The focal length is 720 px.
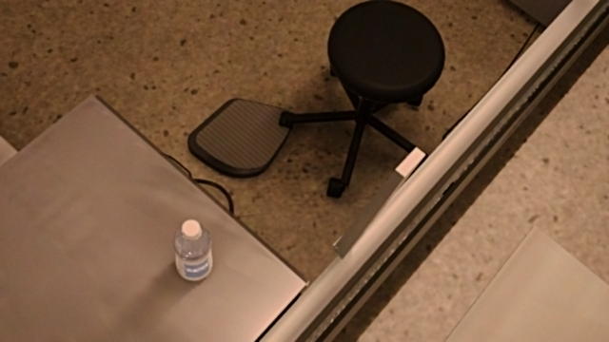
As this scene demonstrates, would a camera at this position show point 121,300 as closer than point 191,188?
Yes

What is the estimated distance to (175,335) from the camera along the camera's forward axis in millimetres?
1305

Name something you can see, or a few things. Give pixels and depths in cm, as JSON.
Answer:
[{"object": "clear plastic water bottle", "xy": [188, 252], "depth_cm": 121.6}]

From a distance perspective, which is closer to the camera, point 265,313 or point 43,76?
point 265,313

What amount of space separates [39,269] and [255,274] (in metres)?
0.400

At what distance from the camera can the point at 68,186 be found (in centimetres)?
140.8

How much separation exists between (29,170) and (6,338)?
0.331 m

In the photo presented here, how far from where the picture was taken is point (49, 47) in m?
2.499

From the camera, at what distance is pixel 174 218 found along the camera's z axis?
140.2cm

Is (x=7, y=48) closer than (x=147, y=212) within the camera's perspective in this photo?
No

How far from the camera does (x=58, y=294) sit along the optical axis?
1314mm

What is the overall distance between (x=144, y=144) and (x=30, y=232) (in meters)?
0.276

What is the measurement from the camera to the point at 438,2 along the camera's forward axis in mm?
2773

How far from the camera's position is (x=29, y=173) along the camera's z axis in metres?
1.411

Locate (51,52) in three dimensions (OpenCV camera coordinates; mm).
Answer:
(-876, -411, 2490)

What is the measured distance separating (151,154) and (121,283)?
274 millimetres

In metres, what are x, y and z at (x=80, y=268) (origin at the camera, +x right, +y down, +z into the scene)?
(-0.418, 0.182, 1.340)

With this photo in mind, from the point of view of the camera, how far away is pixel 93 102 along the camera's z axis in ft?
4.905
